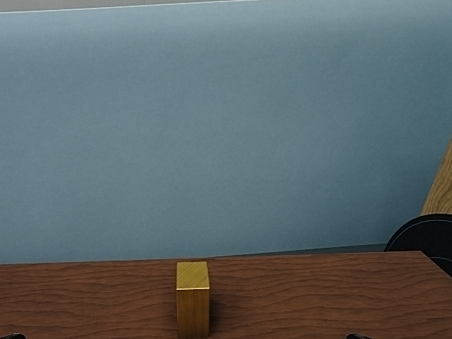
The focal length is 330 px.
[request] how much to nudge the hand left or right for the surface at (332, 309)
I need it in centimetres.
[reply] Right: 6.0 centimetres.
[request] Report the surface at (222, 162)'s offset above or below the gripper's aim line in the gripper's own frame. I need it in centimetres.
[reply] Up: 8.1 centimetres.
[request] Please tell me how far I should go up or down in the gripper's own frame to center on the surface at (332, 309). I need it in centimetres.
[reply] Down: 1.4 centimetres.
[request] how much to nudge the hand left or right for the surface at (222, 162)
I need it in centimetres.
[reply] Right: 3.6 centimetres.
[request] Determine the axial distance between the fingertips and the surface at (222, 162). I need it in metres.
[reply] 0.400 metres.
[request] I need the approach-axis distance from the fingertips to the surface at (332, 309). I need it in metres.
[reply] 0.056 metres.
